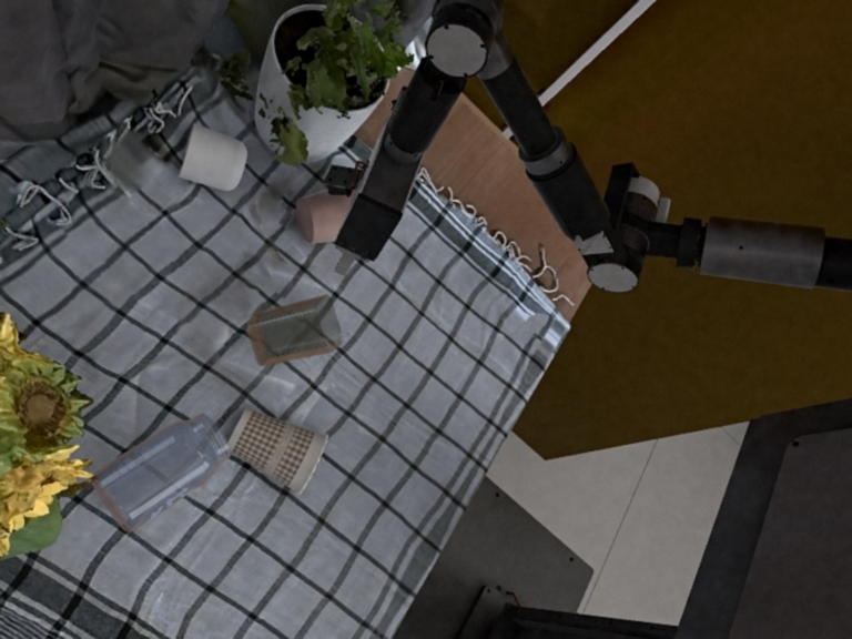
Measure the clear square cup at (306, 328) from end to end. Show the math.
Actual size ≈ 10.6 cm
Edges: (250, 343), (338, 320)
Size in the image = √((338 - 250)² + (343 - 320)²) = 91 px
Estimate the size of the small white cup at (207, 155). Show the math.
Actual size ≈ 6.9 cm
Edges: (185, 149), (244, 167)
Size in the image = √((244 - 185)² + (167 - 149)²) = 62 px
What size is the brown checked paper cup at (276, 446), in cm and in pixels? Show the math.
Actual size ≈ 9.6 cm
Edges: (236, 426), (315, 466)
Size in the image = √((315 - 236)² + (466 - 426)²) = 89 px
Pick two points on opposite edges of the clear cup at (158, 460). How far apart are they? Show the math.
Actual size ≈ 6.9 cm
Edges: (145, 440), (182, 497)
Size in the image = √((182 - 145)² + (497 - 440)²) = 68 px
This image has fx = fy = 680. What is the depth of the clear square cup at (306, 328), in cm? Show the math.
Depth = focal length × actual size / size in the image = 680 × 10.6 / 91 = 79.2 cm
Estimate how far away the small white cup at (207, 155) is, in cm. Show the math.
Depth = focal length × actual size / size in the image = 680 × 6.9 / 62 = 75.7 cm
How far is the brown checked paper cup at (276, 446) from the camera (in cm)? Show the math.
Depth = focal length × actual size / size in the image = 680 × 9.6 / 89 = 73.3 cm
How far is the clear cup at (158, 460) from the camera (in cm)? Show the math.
Depth = focal length × actual size / size in the image = 680 × 6.9 / 68 = 69.0 cm
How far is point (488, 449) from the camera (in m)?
0.92
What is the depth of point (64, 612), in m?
0.65
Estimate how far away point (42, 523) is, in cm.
55.2
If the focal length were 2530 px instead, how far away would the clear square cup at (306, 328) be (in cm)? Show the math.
Depth = focal length × actual size / size in the image = 2530 × 10.6 / 91 = 294.7 cm
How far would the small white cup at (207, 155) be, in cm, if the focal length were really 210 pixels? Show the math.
Depth = focal length × actual size / size in the image = 210 × 6.9 / 62 = 23.4 cm
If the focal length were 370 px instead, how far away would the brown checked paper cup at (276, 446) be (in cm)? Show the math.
Depth = focal length × actual size / size in the image = 370 × 9.6 / 89 = 39.9 cm
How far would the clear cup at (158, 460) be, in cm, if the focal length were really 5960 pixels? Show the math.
Depth = focal length × actual size / size in the image = 5960 × 6.9 / 68 = 604.8 cm
